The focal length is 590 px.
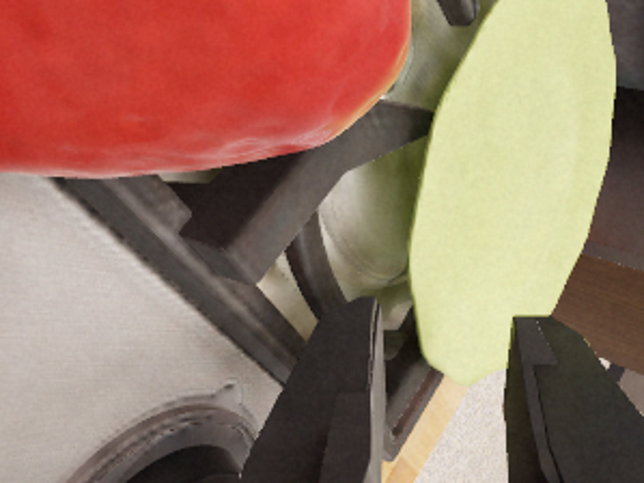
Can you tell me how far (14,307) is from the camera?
0.275 feet

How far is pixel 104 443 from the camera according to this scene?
100 millimetres

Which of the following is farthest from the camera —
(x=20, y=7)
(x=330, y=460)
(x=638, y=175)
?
(x=638, y=175)

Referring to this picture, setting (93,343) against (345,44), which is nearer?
(345,44)

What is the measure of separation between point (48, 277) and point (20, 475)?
0.099 ft

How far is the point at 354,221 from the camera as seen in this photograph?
0.122m

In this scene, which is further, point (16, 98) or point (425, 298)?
point (425, 298)

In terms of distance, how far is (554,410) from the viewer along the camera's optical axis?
2.78 inches

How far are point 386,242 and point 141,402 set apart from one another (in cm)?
6.0

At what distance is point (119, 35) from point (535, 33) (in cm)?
10.2

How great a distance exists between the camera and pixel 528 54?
4.82 inches

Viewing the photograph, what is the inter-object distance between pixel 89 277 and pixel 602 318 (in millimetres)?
717

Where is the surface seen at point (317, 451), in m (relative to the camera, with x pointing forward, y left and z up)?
(0.068, 0.000, -0.025)

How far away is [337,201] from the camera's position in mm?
117

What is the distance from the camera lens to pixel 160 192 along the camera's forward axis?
82 millimetres

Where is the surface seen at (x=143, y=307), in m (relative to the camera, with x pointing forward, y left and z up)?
(0.098, 0.027, -0.011)

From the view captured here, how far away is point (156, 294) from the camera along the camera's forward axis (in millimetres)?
99

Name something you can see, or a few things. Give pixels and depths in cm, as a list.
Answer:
- yellow green plate (507, 123): 12.2 cm
